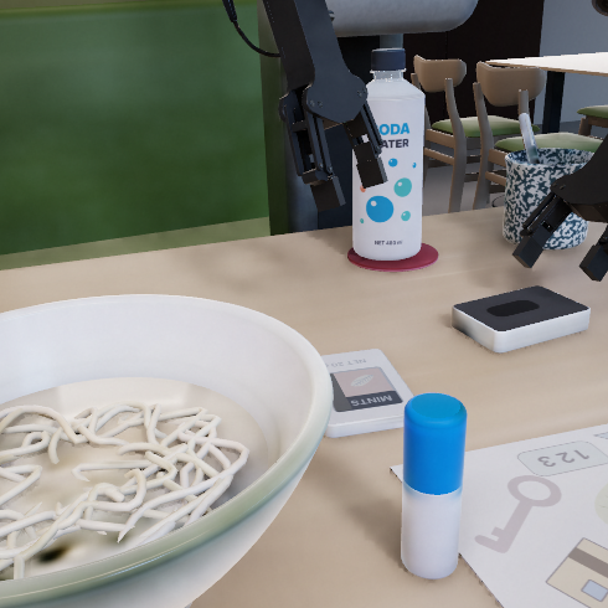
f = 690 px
**Quick one: depth of the red round coaster seen at (405,264) (mm)? Reply in plain English.**
From the lens, the red round coaster seen at (405,264) is about 664 mm away.

**depth of the blue-capped cylinder seen at (418,555)
I need it in mm. Reply in plain English.**
In this image, the depth of the blue-capped cylinder seen at (418,555) is roughly 297 mm.

**Estimate how far from the lens the point at (590,272) is. I need it in mm. Reply in plain English.**
The point at (590,272) is at a depth of 497 mm.

